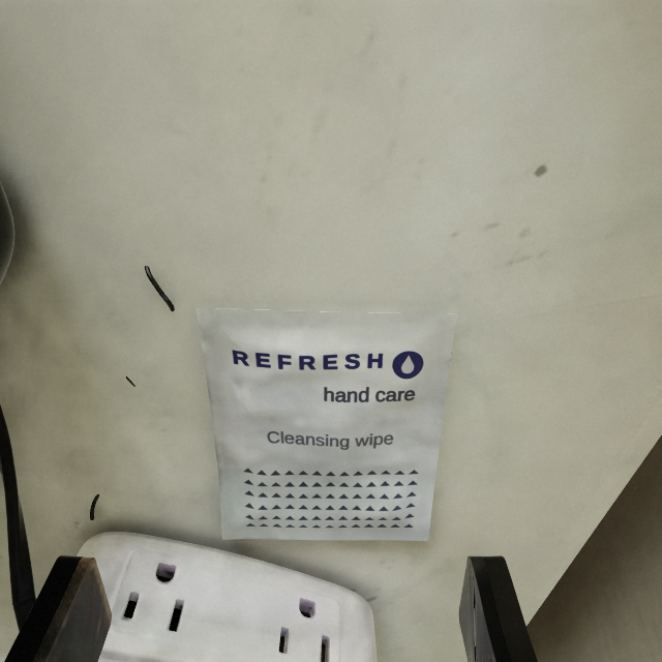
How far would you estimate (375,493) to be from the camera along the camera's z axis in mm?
172

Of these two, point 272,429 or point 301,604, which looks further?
point 301,604

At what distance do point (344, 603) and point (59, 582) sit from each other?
10.3 cm

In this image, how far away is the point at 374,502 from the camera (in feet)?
0.568

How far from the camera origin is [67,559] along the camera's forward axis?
117 millimetres

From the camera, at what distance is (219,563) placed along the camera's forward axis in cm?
18.2

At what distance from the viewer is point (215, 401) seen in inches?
6.24

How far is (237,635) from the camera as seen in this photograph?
0.164 meters

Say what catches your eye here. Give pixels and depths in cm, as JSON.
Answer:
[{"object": "small white packet", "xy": [317, 440], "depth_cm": 16.2}]

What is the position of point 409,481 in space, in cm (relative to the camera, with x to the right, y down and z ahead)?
(2.3, 4.5, 17.1)

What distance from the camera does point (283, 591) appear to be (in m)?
0.182

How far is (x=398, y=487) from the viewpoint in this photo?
17.2 centimetres

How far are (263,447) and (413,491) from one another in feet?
0.156

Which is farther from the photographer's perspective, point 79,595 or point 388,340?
point 388,340

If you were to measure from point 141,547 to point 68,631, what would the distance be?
0.238 ft

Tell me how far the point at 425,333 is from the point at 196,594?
0.339 feet

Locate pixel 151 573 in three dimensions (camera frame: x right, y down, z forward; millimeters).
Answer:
(-54, 72, 172)

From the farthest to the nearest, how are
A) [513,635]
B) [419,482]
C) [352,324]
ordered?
[419,482]
[352,324]
[513,635]
